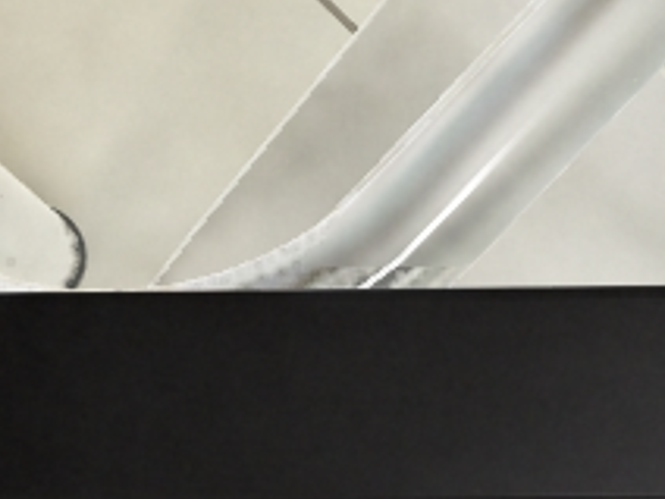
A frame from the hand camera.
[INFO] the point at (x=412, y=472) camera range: 196 mm
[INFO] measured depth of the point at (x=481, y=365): 197 mm
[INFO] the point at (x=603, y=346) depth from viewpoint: 198 mm
